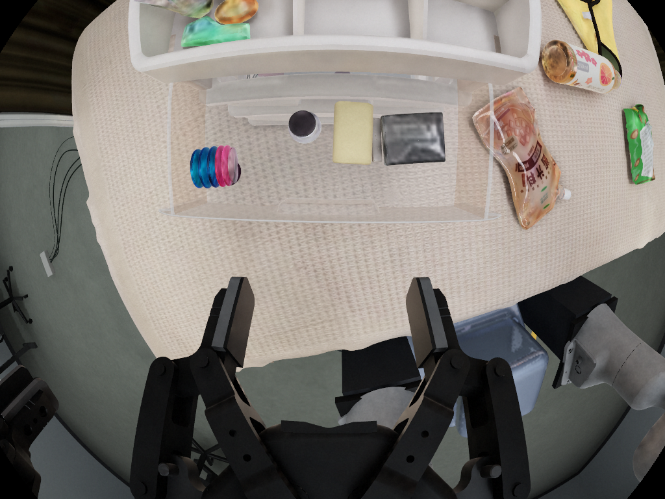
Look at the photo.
depth to the brown pouch seen at column 521, row 171 (cm)	28
extra camera distance the spot at column 145, row 318 compared to the yellow sponge seen at column 360, row 119 (cm)	23
which farther the spot at column 530, row 251 or the spot at column 560, row 373	spot at column 560, row 373
nearer to lens (the spot at column 580, row 148 / the spot at column 209, row 345)	spot at column 209, row 345
straight-line distance the brown pouch seen at column 521, row 171 to the spot at column 122, row 169 (cm)	58
